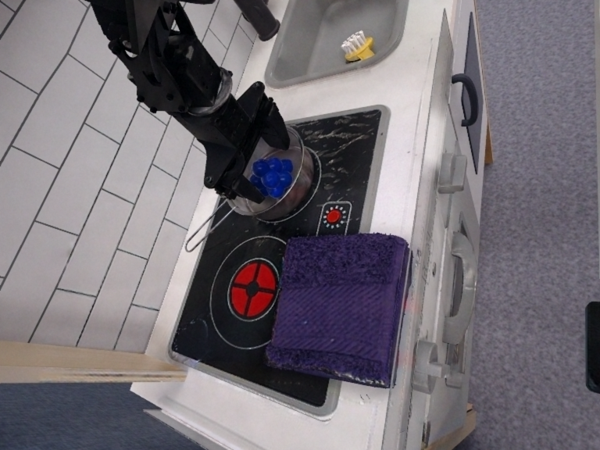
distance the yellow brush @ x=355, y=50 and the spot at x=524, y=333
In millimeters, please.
Approximately 679 millimeters
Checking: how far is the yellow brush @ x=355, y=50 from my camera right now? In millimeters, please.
Approximately 450 millimeters
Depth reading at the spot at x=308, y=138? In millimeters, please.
Approximately 361 millimeters
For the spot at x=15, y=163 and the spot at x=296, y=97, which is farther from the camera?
The spot at x=296, y=97
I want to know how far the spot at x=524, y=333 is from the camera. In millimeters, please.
Approximately 725 millimeters
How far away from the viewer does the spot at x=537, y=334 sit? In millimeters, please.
Approximately 713 millimeters
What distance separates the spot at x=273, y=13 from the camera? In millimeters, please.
Approximately 505 millimeters
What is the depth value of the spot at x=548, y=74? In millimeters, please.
Approximately 910 millimeters
